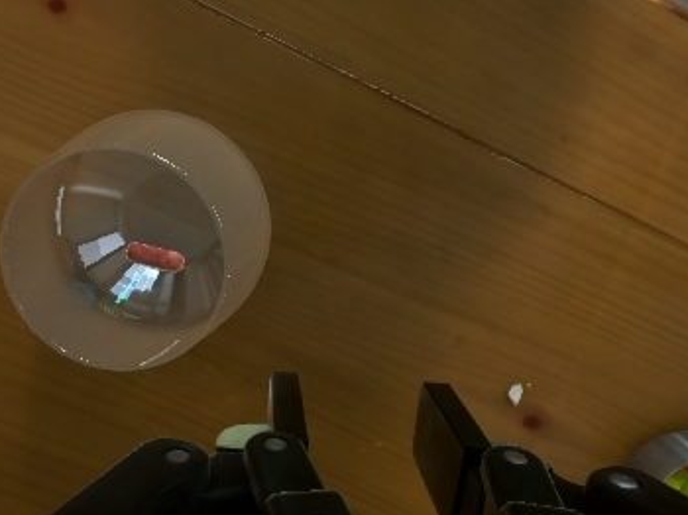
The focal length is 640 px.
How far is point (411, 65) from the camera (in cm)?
27.4
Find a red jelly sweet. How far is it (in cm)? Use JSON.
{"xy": [140, 252], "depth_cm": 27.8}
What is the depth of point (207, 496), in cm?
11.3
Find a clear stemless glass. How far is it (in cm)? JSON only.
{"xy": [50, 252], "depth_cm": 25.3}
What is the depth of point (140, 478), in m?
0.106
